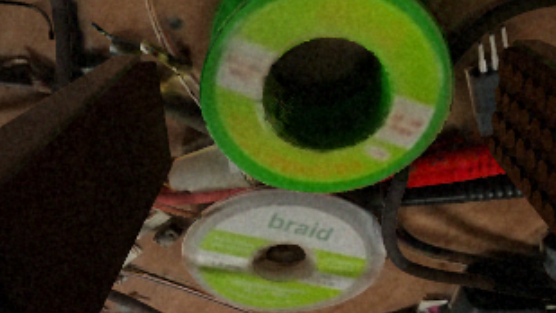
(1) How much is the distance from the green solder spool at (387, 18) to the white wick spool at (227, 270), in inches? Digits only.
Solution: 3.4
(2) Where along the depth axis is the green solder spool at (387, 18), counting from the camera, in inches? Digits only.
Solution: 3.6
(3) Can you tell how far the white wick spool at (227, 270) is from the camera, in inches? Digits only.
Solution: 5.8
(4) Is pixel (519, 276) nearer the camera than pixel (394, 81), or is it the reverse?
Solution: pixel (394, 81)
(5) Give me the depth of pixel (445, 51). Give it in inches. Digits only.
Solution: 3.7
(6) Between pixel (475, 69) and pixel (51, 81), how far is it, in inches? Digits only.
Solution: 3.7
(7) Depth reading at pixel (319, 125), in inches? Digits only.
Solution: 4.6
